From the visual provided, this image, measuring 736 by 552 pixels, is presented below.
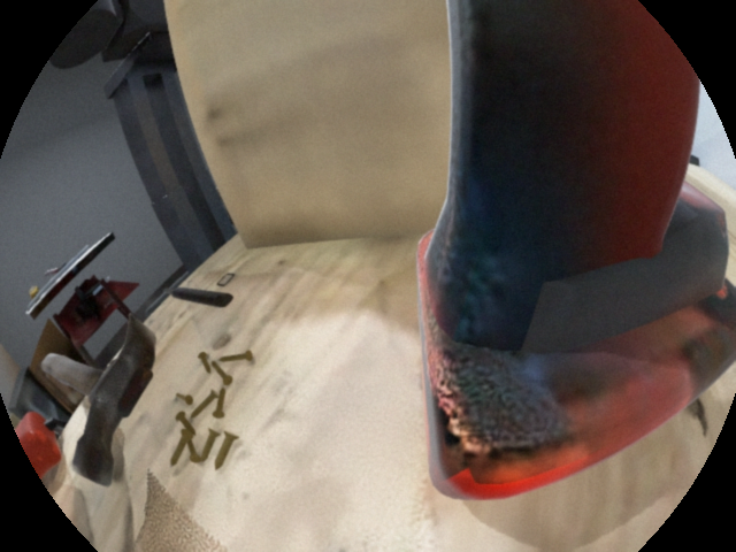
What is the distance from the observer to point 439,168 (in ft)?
0.51

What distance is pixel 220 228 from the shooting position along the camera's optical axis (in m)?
0.56

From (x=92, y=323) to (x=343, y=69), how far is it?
1.60 m

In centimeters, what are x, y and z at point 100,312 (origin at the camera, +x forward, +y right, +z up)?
(87.5, -139.6, -18.9)

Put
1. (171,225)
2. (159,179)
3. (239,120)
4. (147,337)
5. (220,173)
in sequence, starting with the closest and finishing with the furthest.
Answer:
(147,337), (239,120), (220,173), (159,179), (171,225)

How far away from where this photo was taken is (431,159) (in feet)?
0.51

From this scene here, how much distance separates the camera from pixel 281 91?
143mm

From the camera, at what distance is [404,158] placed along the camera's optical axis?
6.21 inches

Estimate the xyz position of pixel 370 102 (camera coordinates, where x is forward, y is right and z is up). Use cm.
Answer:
(13.9, 0.2, 10.6)

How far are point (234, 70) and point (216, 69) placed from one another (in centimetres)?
1.8

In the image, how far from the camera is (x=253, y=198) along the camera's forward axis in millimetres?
203

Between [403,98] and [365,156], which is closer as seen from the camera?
[403,98]

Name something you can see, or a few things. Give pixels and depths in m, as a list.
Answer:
- table saw (104, 303): 0.903 m

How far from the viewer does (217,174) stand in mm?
194

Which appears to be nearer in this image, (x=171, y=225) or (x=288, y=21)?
(x=288, y=21)

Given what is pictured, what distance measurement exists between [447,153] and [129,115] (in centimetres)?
59.2

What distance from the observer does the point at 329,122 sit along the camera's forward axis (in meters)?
0.15

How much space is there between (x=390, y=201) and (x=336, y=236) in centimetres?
5.4
